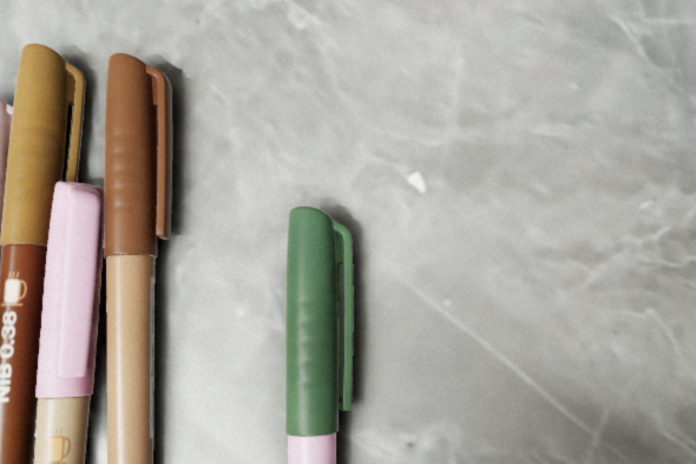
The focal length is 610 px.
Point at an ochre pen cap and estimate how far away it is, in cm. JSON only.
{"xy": [53, 89], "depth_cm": 17.3}
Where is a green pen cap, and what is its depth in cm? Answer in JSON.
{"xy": [332, 339], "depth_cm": 15.6}
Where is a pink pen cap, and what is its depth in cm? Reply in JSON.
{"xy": [70, 219], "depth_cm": 15.9}
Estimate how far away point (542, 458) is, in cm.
15.8
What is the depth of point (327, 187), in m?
0.17
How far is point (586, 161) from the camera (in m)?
0.17
